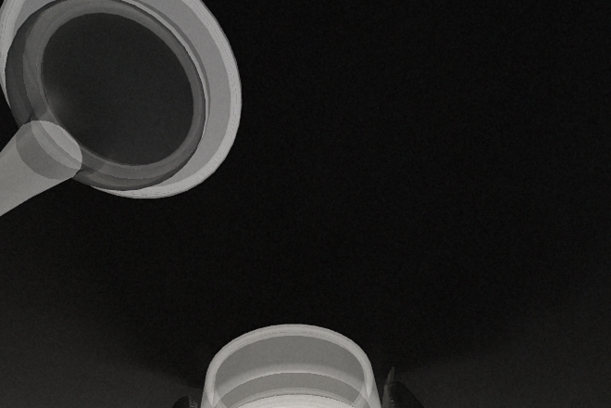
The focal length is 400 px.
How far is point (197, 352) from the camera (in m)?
0.098
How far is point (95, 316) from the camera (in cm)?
9.0
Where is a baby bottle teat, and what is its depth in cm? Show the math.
Location: (170, 66)
Edge pixels: (9, 106), (241, 106)
Apparent span = 241 - 9 = 232 px
Actual span ≈ 3.1 cm
Depth = focal length * actual span / apparent span = 400 * 3.1 / 232 = 5.3 cm
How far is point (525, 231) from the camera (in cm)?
8.3
